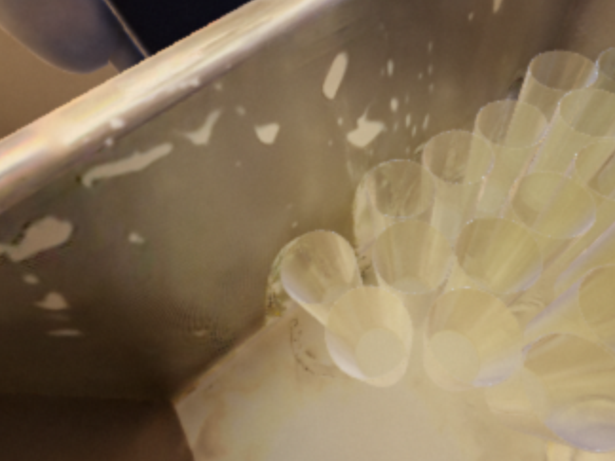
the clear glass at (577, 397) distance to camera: 27.1 cm.
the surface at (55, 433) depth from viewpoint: 27.8 cm.
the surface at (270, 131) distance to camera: 22.0 cm.
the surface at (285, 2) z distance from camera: 16.7 cm.
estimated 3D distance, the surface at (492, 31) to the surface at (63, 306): 39.2 cm.
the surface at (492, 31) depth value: 27.5 cm.
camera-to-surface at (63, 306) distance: 23.4 cm.
